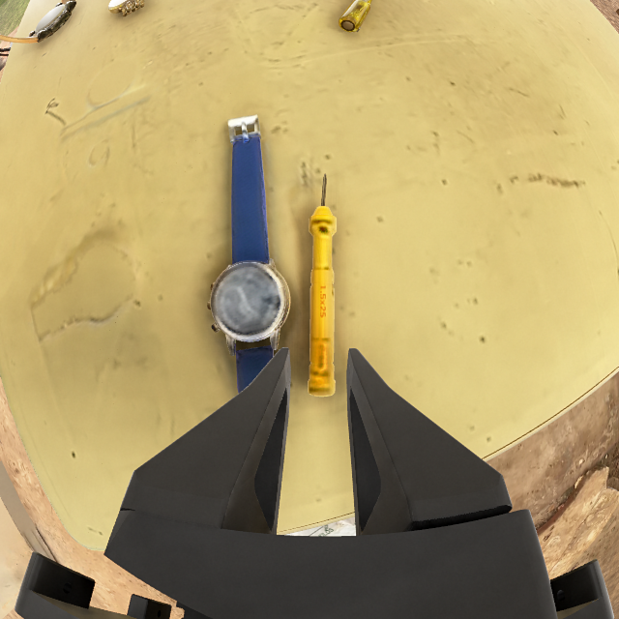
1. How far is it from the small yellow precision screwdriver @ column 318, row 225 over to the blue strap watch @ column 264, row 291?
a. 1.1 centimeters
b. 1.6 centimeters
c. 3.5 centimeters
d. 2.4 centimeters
c
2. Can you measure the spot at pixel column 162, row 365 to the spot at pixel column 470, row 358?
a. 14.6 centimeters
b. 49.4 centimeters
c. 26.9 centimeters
a
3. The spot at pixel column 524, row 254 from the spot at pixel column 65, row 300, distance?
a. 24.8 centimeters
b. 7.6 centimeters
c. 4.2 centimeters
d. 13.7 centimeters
a
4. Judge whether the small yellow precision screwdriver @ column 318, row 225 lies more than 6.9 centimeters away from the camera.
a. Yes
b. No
a
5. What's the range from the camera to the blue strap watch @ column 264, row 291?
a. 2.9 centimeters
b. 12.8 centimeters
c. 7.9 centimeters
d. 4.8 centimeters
b
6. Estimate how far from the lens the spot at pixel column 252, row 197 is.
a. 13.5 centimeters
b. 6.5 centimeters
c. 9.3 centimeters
a
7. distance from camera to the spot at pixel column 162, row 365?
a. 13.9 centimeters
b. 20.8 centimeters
a
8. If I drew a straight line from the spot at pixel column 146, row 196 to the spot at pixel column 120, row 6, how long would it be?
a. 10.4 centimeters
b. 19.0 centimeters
b
